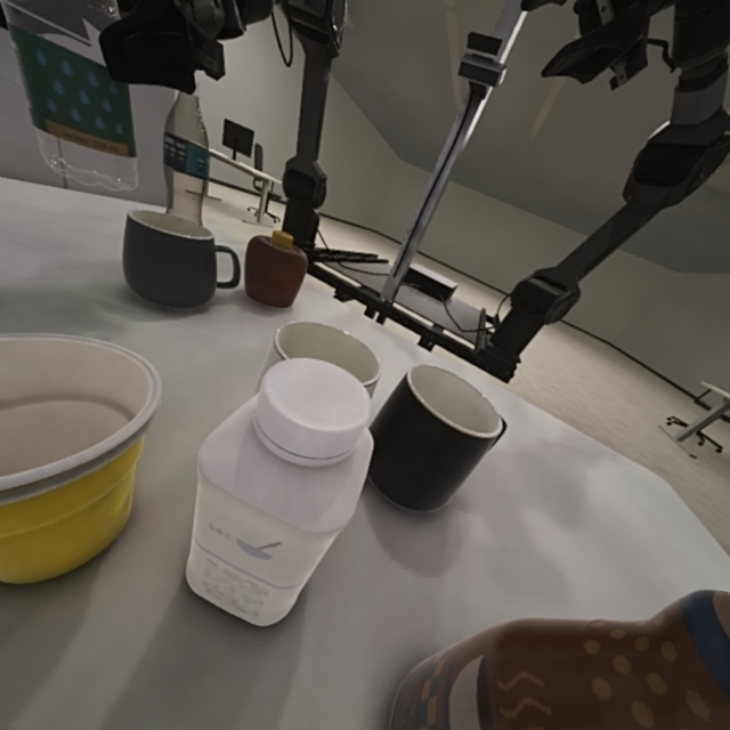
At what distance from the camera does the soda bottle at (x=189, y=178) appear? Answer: Maybe 43.5 centimetres.
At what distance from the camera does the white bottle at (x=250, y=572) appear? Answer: Maybe 10.1 centimetres.
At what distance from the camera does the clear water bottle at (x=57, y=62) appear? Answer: Maybe 17.1 centimetres.
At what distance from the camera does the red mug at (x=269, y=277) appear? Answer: Maybe 38.1 centimetres.
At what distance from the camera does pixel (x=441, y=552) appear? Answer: Maybe 19.1 centimetres.
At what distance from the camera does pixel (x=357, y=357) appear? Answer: Maybe 22.8 centimetres.
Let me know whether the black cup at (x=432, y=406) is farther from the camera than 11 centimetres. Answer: Yep
